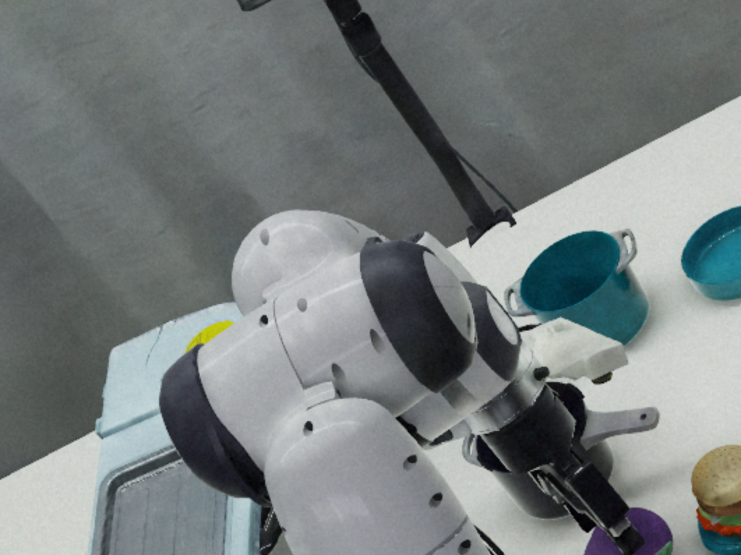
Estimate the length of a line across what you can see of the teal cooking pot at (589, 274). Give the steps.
Actual size: about 12.2 cm
Edges: (531, 262), (646, 292)
Size in pixels = sqrt((646 - 531)^2 + (292 - 262)^2) = 119 px
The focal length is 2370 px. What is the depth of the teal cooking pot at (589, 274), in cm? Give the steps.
Depth = focal length * actual size / size in pixels = 2370 * 12.2 / 119 = 243.0 cm
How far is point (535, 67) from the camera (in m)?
2.756
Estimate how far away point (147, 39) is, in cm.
269.3
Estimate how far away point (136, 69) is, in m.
2.719
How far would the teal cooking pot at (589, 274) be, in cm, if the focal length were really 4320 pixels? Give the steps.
Depth = focal length * actual size / size in pixels = 4320 * 12.2 / 119 = 442.9 cm
